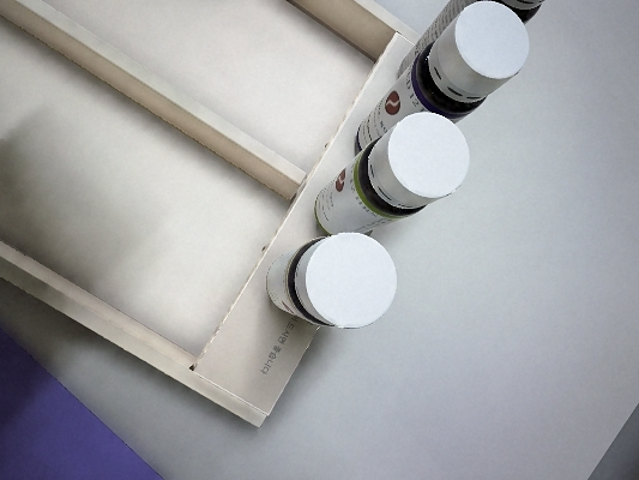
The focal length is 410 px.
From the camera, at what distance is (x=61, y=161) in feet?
0.570

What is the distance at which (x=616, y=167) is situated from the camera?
9.47 inches

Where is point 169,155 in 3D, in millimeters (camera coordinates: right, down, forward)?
(-69, -39, 185)

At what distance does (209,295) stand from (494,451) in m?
0.158

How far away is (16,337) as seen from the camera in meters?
0.165

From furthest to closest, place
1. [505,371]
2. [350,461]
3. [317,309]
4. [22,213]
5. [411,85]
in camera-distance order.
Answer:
[505,371] → [350,461] → [22,213] → [411,85] → [317,309]

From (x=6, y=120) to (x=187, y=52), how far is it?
8.4cm

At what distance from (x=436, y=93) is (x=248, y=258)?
108 millimetres

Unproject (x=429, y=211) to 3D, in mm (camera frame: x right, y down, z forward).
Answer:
(56, -14, 212)

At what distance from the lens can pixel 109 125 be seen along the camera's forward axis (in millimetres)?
180

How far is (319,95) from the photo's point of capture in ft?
0.670

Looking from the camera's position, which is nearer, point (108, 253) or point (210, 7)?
point (108, 253)

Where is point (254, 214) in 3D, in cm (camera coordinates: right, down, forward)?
(-3.0, -1.2, 19.0)

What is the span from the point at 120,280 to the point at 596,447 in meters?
0.249

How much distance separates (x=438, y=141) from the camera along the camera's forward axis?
9.9cm

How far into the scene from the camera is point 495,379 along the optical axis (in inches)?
8.26

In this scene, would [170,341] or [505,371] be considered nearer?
[170,341]

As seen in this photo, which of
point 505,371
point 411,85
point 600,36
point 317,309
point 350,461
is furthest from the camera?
point 600,36

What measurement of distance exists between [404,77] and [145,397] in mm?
162

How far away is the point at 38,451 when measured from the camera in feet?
0.525

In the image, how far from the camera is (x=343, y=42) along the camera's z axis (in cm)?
21.0

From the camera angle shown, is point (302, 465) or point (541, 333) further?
point (541, 333)
